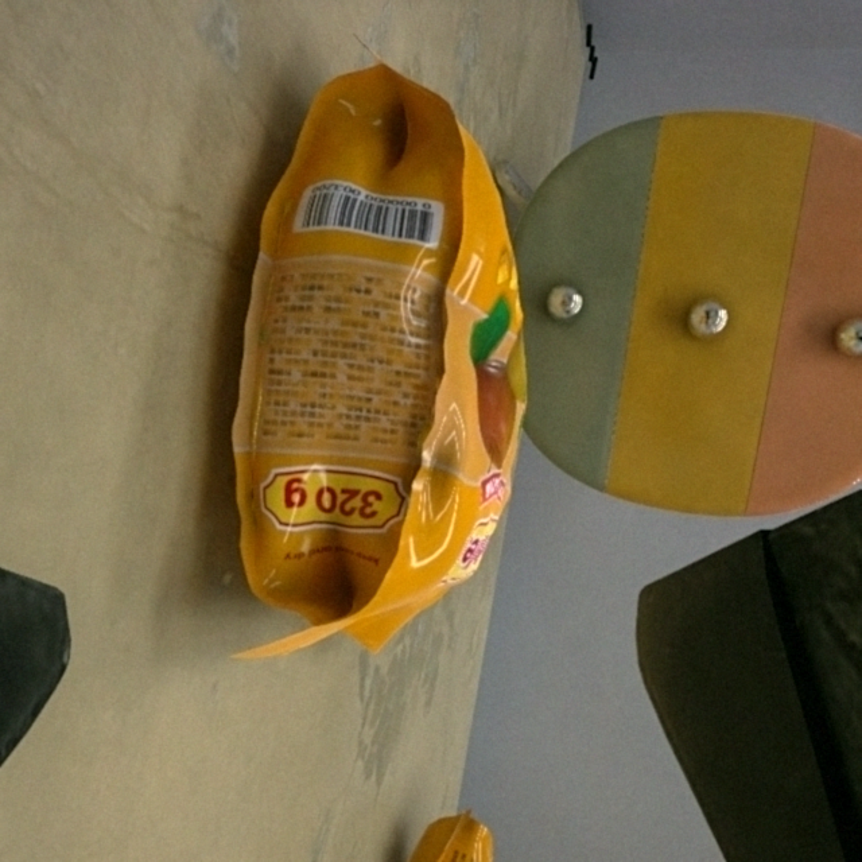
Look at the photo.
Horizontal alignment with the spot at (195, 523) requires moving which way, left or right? left
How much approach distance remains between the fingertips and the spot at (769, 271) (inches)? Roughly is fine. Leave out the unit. 12
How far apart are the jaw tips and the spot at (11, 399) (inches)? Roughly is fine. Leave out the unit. 3
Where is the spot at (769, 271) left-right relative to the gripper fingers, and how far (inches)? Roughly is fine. 8 right
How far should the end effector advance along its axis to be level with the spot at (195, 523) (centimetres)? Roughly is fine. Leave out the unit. 8
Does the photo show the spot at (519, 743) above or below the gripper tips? below
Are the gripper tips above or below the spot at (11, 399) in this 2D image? below
